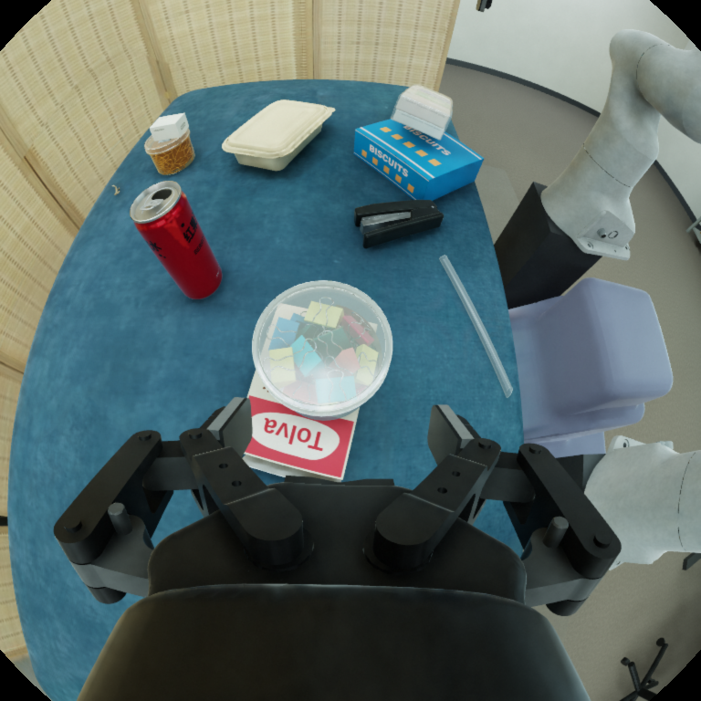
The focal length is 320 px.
Question: Compare the red soda can located at (193, 272) with the black stapler located at (392, 214): which one is closer to the camera? Tell me briefly.
Answer: The red soda can, I think.

Question: Give an estimate of the distance between the spot at (55, 411) and the red soda can located at (193, 272). Tell me briefly.
Answer: My estimate is 28.6 cm.

Question: whats closer to the camera the spot at (381, 640) or the straw located at (457, 282)
Tell me briefly.
Answer: It looks like the spot at (381, 640) is nearer.

Question: Find the depth of the spot at (10, 247). Tell me briefly.
Answer: Around 49.8 cm.

Question: Please tell me the depth of the spot at (48, 492) as seen from the camera. Tell me briefly.
Answer: Somewhere near 25.3 cm.

Question: the depth at the spot at (302, 244)? Tell me briefly.
Answer: Roughly 39.3 cm.

Question: In terms of distance to the camera, which is greater: the spot at (365, 470) or the spot at (462, 643)? Tell me briefly.
Answer: The more distant is the spot at (365, 470).

Question: Tell me the distance from the viewpoint to the spot at (55, 411). Tell me briefly.
Answer: Approximately 29.3 cm.

